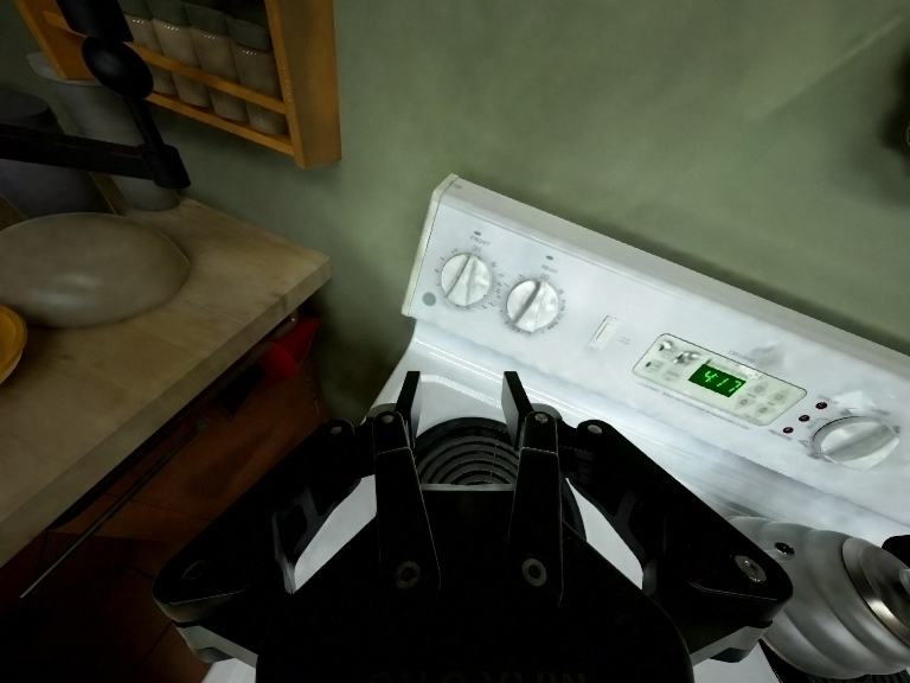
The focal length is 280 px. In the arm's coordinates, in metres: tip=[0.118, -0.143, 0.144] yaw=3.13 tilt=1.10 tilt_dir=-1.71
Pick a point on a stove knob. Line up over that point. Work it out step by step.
Stove knob: at (472, 286)
Where the gripper would land: (415, 479)
Offset right in the image ≈ 0.024 m
Offset up in the image ≈ 0.142 m
Image right, in the arm's axes = (cos(yaw), sin(yaw)) = (cos(3.13), sin(3.13)) = (-1.000, 0.012)
Image up, in the arm's axes = (-sin(yaw), cos(yaw)) = (-0.012, -1.000)
Move = offset right × image right + offset up × image up = 0.024 × (-1.000, 0.012) + 0.142 × (-0.012, -1.000) = (-0.026, -0.142) m
New position = tip + move = (0.118, -0.143) + (-0.026, -0.142) = (0.092, -0.285) m
Distance to move = √((-0.026)² + (-0.142)²) = 0.144 m
Lined up before moving (within 0.02 m)? 0.144 ≥ 0.02, so no
